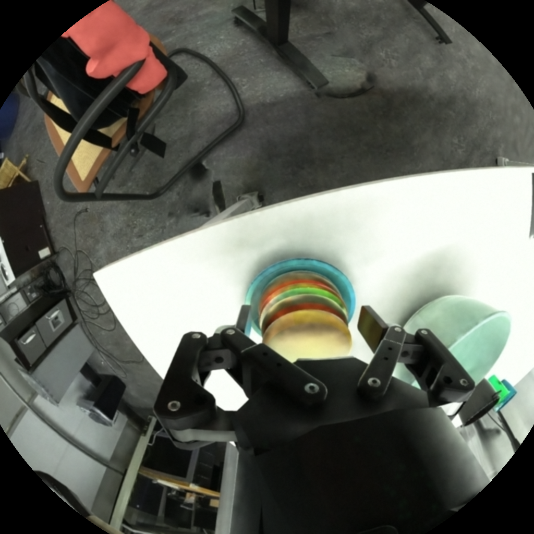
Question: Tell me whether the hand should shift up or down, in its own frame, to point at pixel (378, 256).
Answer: Up

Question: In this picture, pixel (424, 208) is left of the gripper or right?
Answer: Right

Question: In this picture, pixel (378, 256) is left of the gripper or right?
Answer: Right

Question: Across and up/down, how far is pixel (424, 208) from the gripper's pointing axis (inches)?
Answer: Right: 4.4 inches / up: 3.5 inches

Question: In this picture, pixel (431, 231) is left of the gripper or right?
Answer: Right

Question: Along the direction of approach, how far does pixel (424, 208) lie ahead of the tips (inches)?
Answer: About 0.4 inches

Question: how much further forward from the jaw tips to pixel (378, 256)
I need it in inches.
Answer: About 0.7 inches

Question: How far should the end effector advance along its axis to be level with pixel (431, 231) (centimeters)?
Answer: About 1.3 centimeters

